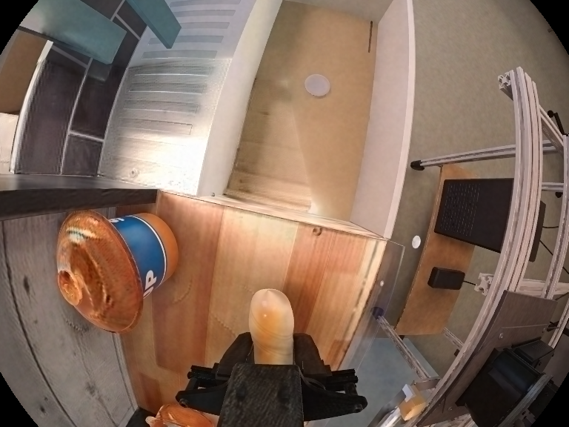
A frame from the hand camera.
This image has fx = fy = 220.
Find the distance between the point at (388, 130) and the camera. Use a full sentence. The distance from the camera to the point at (388, 130) is 8.0 inches.
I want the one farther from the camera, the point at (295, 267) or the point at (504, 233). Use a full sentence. In this photo, of the point at (295, 267) and the point at (504, 233), the more distant one is the point at (504, 233).
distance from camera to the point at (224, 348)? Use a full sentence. The z-distance from the camera to the point at (224, 348) is 7.3 inches.
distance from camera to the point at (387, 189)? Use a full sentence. From the lens, the point at (387, 189) is about 7.5 inches away.
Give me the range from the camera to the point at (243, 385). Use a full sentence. From the lens, the point at (243, 385) is about 2.7 inches away.
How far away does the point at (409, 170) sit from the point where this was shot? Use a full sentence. The depth of the point at (409, 170) is 27.9 inches.
